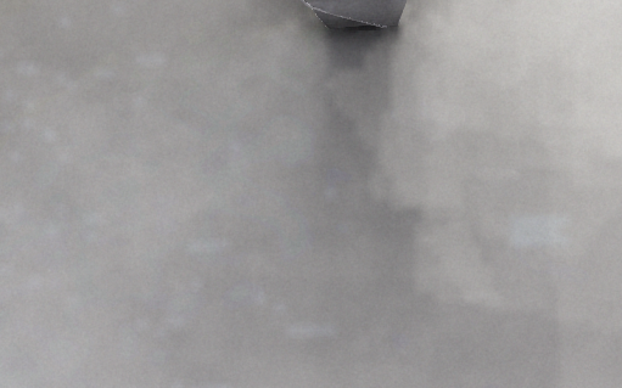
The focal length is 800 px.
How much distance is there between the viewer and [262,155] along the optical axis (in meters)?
0.118

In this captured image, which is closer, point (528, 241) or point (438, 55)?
point (528, 241)

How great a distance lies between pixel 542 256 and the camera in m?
0.105

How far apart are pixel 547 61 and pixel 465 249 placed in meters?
0.038

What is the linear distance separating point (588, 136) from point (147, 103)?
0.067 metres

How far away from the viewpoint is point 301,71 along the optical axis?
0.128 metres

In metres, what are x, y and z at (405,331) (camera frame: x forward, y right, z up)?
(0.100, 0.012, -0.017)

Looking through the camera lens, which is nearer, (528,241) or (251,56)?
(528,241)

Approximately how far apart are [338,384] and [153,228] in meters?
0.035

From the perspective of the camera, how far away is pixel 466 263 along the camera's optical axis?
105 mm

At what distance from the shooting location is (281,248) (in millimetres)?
108

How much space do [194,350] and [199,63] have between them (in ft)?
0.169

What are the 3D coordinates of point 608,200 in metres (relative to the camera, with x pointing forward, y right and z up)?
(0.110, 0.041, -0.001)

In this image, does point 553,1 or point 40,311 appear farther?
point 553,1

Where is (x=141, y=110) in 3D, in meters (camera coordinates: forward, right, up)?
(0.125, -0.027, 0.013)

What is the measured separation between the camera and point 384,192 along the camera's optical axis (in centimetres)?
11.3

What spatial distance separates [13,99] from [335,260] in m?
0.061

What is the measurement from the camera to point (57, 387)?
0.321 ft

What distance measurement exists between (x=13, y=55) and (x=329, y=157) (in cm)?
5.9

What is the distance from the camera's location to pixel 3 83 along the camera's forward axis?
13.1 centimetres

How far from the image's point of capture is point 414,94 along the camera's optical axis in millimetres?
124
